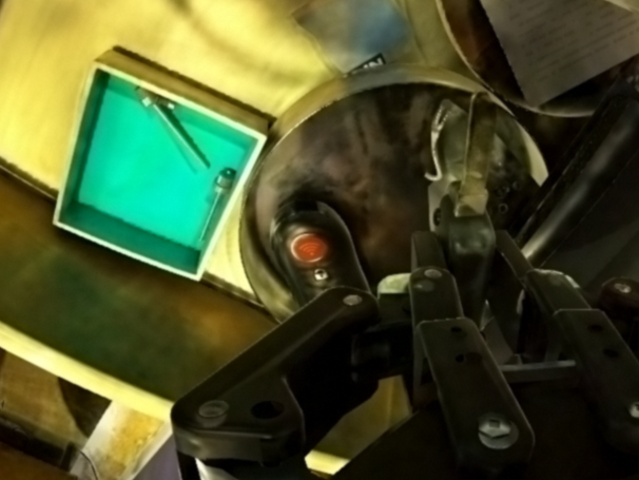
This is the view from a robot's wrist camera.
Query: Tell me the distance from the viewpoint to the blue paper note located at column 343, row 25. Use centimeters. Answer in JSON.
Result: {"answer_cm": 17.3}
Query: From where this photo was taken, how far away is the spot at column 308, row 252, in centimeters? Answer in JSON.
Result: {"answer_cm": 20.4}
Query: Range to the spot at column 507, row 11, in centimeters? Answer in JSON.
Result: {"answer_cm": 16.4}
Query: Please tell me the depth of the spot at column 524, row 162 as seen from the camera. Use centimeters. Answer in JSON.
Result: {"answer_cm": 20.9}
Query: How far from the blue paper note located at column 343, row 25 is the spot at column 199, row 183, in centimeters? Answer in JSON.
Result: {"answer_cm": 8.5}
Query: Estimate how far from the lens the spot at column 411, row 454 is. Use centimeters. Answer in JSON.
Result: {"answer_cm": 7.6}
